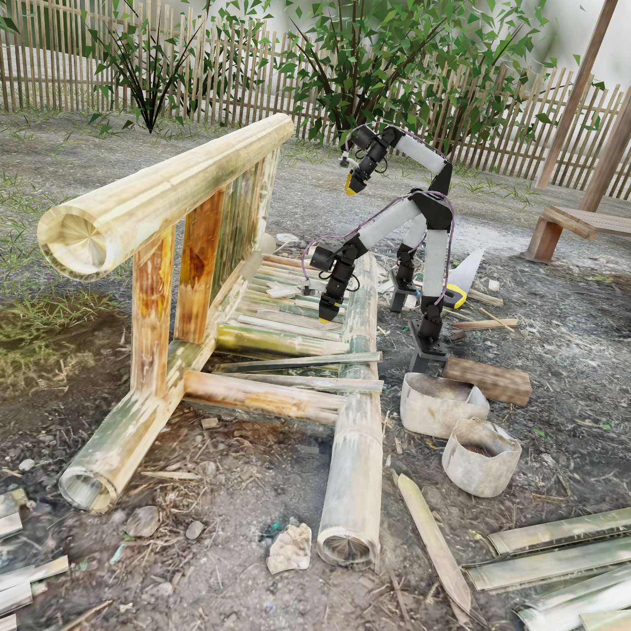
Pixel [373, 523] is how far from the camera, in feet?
2.9 ft.
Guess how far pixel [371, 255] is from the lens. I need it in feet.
7.0 ft.
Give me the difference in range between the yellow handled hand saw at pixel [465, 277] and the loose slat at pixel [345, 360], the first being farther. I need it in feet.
2.8 ft.
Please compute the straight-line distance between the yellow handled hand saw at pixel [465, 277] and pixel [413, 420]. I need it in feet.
3.6 ft.
